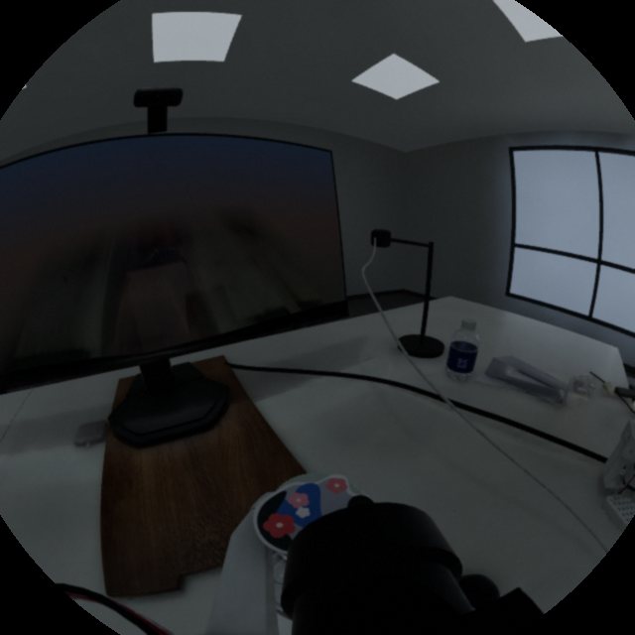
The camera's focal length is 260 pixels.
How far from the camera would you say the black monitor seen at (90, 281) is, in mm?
roughly 240 millimetres
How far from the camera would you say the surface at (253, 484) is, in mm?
roughly 236 millimetres
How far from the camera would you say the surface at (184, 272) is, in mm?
roughly 316 millimetres
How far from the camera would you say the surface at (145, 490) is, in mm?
roughly 199 millimetres
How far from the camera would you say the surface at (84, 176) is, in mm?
roughly 208 millimetres
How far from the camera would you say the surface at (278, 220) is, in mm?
roughly 387 millimetres
